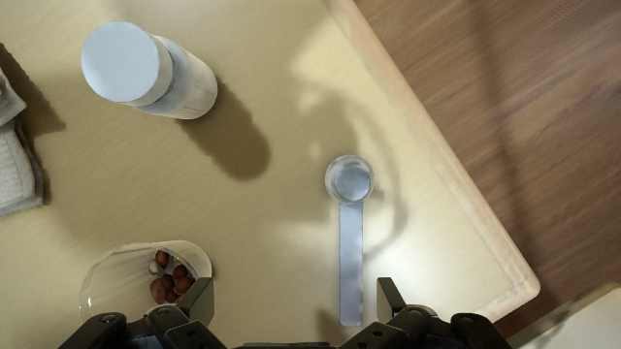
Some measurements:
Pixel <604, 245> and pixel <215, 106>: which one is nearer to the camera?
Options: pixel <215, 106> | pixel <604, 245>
pixel <215, 106>
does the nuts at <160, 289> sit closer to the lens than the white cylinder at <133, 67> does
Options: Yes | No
No
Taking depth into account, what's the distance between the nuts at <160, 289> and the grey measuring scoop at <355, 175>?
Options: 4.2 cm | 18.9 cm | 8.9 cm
18.9 cm
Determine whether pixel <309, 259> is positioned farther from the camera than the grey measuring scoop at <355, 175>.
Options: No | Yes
Yes
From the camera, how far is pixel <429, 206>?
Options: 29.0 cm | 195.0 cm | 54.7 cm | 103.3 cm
29.0 cm
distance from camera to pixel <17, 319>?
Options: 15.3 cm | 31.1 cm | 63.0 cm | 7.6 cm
31.1 cm
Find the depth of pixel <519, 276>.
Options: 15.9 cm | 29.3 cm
29.3 cm
